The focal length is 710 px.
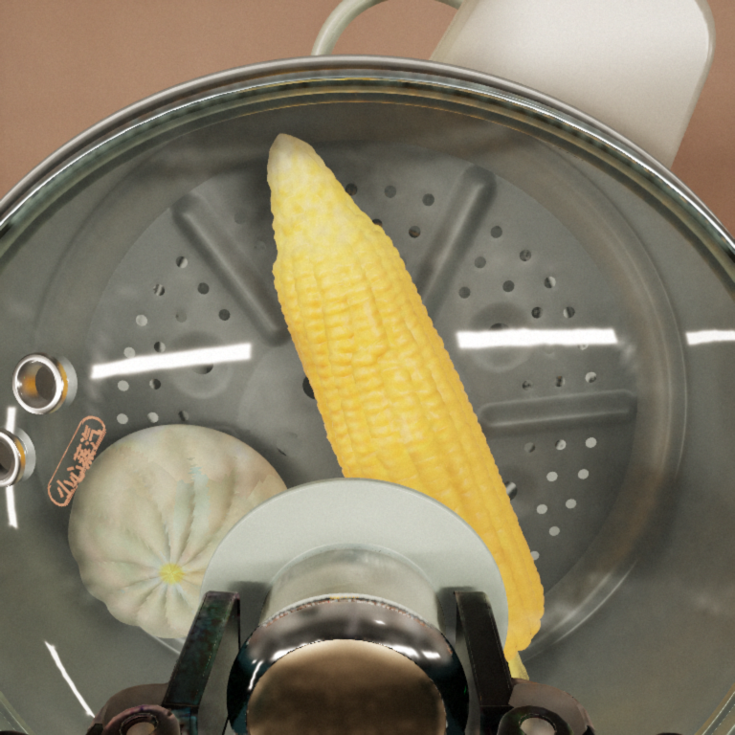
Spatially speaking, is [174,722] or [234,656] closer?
[174,722]

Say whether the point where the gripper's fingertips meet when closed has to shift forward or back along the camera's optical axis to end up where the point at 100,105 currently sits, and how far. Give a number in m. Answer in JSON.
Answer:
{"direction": "forward", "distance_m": 0.198}

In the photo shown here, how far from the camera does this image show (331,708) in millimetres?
130

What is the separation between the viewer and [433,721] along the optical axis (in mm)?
132

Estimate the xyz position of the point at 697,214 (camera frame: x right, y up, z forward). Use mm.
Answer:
(74, 34, 159)

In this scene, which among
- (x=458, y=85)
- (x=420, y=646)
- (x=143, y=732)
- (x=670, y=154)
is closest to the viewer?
(x=143, y=732)

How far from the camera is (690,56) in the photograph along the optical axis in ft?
0.553

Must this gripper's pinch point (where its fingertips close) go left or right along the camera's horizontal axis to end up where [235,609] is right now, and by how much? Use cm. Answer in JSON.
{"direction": "left", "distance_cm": 2.5}

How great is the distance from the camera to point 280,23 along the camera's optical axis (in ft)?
1.134

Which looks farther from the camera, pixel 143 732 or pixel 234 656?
pixel 234 656

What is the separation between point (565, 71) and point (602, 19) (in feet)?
0.045

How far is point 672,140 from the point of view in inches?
6.84

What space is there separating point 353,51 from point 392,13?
25 millimetres

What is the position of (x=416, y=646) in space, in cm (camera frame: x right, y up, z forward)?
(0.9, -5.0, 12.9)

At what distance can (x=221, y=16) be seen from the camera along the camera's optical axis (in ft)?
1.132

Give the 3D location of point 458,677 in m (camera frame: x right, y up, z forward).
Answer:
(0.017, -0.058, 0.133)

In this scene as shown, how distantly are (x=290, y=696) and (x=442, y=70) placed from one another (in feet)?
0.431

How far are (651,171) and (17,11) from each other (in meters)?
0.326

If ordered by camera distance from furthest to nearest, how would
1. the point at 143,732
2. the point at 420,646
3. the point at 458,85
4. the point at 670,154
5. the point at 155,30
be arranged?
the point at 155,30 > the point at 670,154 > the point at 458,85 > the point at 420,646 > the point at 143,732

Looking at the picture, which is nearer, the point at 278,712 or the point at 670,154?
the point at 278,712

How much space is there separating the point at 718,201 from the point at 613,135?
248 mm

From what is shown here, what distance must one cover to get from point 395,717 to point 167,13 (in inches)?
13.15

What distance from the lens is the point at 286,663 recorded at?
0.129 metres

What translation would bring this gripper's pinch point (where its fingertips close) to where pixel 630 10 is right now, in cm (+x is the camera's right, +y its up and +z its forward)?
(6.4, 14.2, 0.6)

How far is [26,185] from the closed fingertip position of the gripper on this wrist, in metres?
0.126

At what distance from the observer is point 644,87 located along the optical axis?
170 mm

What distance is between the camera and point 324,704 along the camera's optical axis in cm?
13.0
